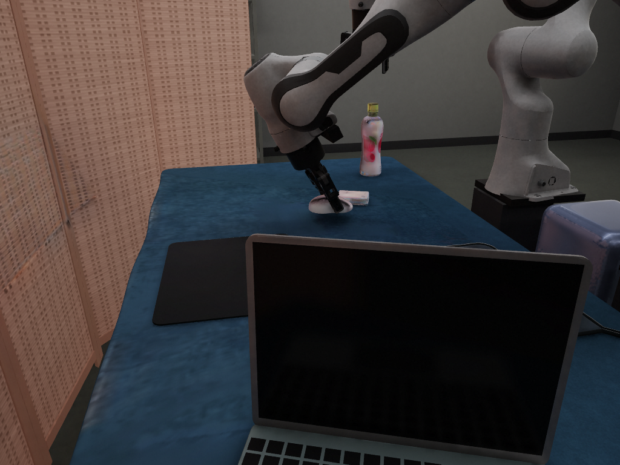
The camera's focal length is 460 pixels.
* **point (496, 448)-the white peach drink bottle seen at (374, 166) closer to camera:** point (496, 448)
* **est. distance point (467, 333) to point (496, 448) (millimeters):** 128
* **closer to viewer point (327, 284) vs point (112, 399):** point (327, 284)
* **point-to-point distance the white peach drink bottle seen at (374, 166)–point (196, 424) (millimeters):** 980
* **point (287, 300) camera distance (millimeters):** 422
